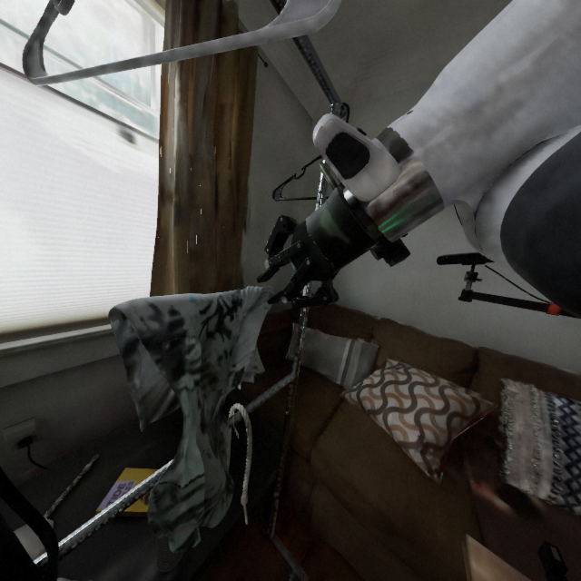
Prompt: Estimate the distance from the camera to the white plastic hanger located at (295, 14).
Response: Approx. 5.2 inches

Prompt: How far is the metal clothes stand located at (278, 547) from the wavy patterned cushion located at (432, 413)?
Response: Approx. 32.6 inches

Prompt: How much more distant than the metal clothes stand located at (278, 547) is the point at (354, 292)?
Response: Approx. 40.1 inches

Prompt: I need to know: is the point at (329, 395) nearer the camera than the wavy patterned cushion located at (432, 413) is? Yes or no?
Response: No

Prompt: does the grey-green patterned cloth located at (181, 329) sit further than 3 inches away from the lens
Yes or no?
Response: Yes

Prompt: Checking: how far is the fringed patterned fabric located at (551, 430) from my camera right now?
Response: Approx. 28.7 inches

